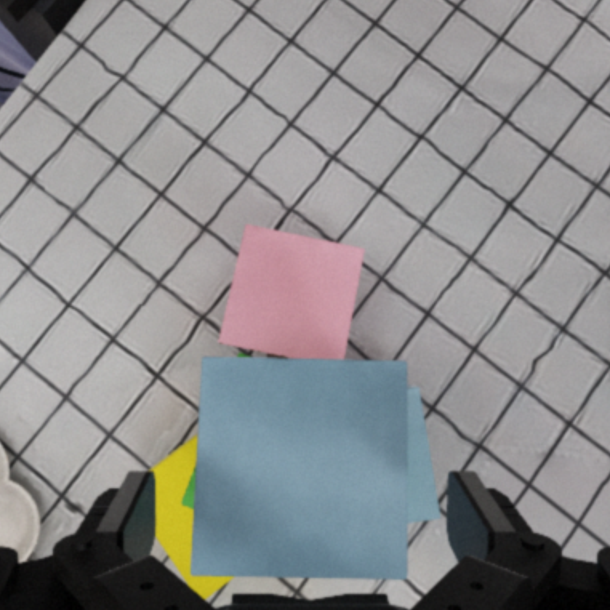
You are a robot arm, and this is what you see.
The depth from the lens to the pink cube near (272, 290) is 36.4 centimetres.
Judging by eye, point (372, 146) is 44.2 centimetres from the camera.
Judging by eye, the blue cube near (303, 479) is 22.0 centimetres from the camera.
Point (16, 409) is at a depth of 42.3 centimetres.
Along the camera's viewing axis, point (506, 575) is 13.0 centimetres out.
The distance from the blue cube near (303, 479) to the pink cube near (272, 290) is 16.0 centimetres.
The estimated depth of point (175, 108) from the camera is 44.0 centimetres.
